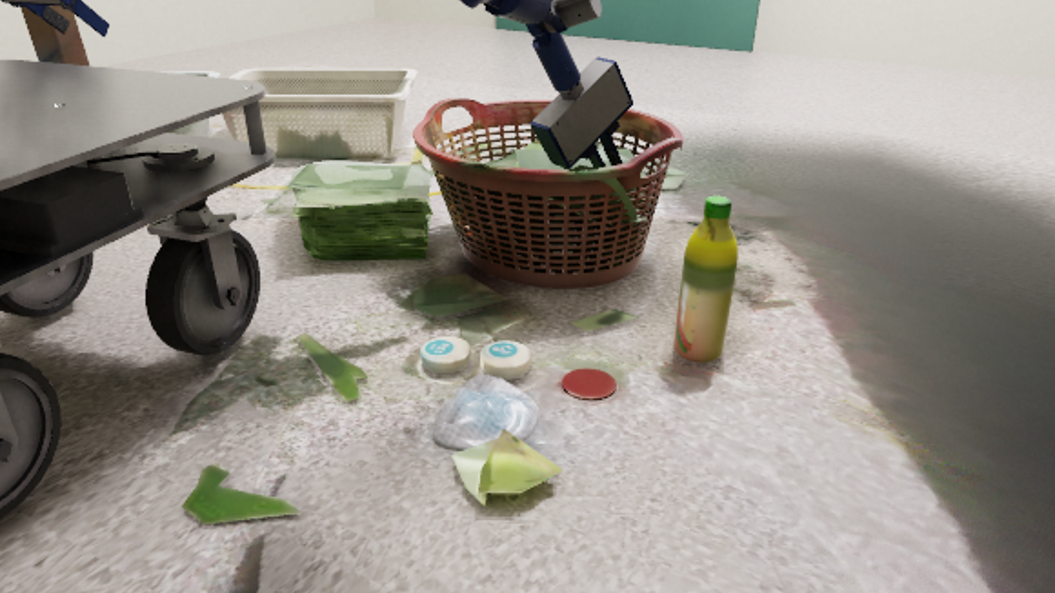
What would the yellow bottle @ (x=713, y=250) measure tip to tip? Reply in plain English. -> The actual length of the yellow bottle @ (x=713, y=250) is close to 0.204 m.
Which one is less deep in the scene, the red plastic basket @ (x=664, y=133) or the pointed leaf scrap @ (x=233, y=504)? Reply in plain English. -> Out of the red plastic basket @ (x=664, y=133) and the pointed leaf scrap @ (x=233, y=504), closest to the camera is the pointed leaf scrap.
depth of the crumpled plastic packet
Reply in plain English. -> The distance between the lens and the crumpled plastic packet is 0.896 m.
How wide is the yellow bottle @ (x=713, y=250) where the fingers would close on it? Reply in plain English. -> For the yellow bottle @ (x=713, y=250), the width is 0.069 m.
